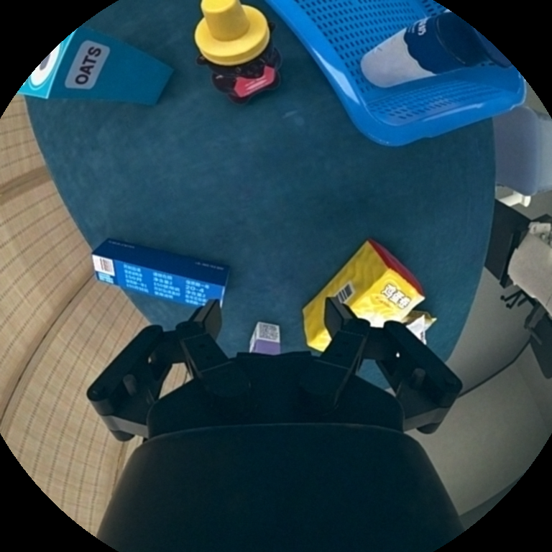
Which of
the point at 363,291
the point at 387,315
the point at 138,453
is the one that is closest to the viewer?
the point at 138,453

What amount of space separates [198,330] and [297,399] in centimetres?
6.2

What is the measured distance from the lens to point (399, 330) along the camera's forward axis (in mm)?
95

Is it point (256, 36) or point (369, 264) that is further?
point (369, 264)

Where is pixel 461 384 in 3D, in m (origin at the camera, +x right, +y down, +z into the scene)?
(0.067, 0.039, 0.052)

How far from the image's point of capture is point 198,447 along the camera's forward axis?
0.073ft

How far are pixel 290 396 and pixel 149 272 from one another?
0.265 m

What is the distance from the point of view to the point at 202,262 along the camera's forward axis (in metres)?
0.299

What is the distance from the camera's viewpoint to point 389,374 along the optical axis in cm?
9.1

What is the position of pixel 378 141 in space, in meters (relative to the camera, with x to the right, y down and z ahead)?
(0.076, -0.100, 0.129)

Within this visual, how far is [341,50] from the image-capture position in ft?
0.471

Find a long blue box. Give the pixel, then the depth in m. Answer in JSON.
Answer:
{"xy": [147, 277], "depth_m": 0.263}

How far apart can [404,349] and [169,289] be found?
0.919ft

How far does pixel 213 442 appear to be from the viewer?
2.3cm

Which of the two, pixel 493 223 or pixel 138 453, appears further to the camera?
pixel 493 223

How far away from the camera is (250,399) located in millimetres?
58

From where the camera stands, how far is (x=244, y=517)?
12 mm

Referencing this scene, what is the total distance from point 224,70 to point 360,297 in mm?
267
